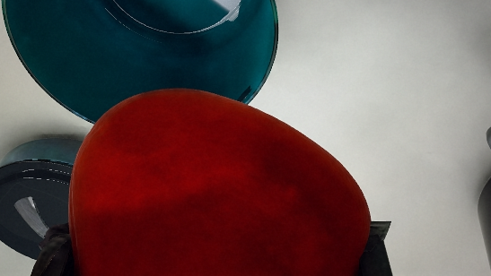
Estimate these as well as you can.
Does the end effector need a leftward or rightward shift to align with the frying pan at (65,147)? Left.
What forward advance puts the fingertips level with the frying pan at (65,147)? 16.8 centimeters.
